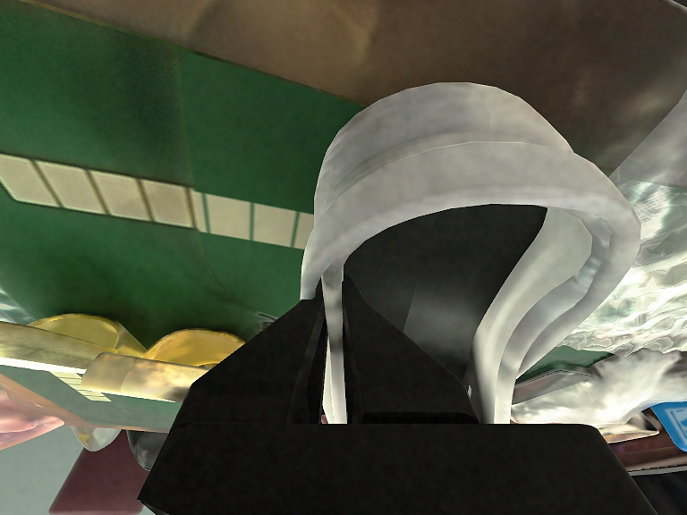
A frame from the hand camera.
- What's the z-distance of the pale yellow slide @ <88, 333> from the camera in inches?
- ~13.1 in.
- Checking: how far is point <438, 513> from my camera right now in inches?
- ~1.5 in.
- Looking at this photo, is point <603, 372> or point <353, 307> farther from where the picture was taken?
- Point <603, 372>.
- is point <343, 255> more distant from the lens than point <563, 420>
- No.
